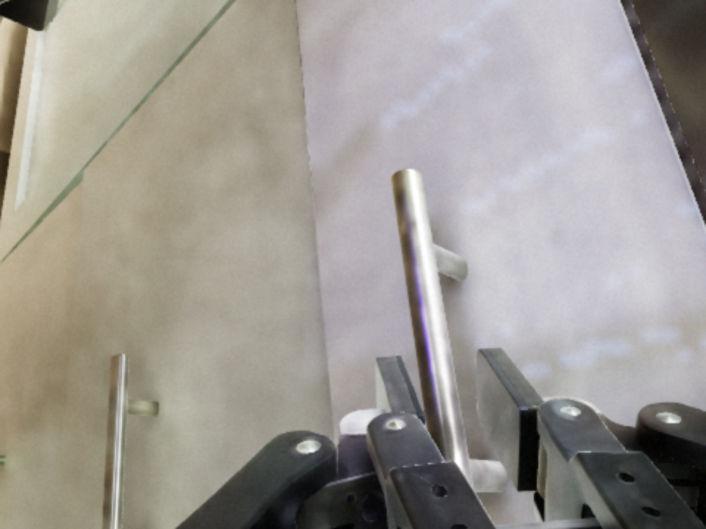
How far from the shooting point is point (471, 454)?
205mm

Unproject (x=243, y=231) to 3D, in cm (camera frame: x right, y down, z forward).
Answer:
(-6.4, -1.9, 35.4)

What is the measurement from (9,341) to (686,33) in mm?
653

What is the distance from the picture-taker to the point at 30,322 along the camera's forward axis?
59.5cm

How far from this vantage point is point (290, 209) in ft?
1.07

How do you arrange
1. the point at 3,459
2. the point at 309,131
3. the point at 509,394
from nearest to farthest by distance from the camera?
the point at 509,394 < the point at 309,131 < the point at 3,459

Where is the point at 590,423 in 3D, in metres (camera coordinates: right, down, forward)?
(0.047, 0.032, 0.120)

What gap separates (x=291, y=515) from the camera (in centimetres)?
10.4

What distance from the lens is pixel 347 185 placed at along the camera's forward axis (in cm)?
28.9

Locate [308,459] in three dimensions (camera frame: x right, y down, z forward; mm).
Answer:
(-8, 36, 111)

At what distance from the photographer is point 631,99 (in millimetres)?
197

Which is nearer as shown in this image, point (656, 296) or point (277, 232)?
point (656, 296)

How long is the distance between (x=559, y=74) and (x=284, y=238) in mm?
160

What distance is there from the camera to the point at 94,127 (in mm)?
597

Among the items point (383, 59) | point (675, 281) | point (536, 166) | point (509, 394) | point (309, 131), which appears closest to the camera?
point (509, 394)

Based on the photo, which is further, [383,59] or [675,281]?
[383,59]

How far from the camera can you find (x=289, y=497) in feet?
0.34

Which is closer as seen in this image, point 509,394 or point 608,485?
point 608,485

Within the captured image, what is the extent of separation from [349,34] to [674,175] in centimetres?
19.1

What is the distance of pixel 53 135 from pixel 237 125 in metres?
0.46

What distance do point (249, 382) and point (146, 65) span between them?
1.130 feet

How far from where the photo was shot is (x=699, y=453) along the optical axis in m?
0.11

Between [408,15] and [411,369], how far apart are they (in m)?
0.17
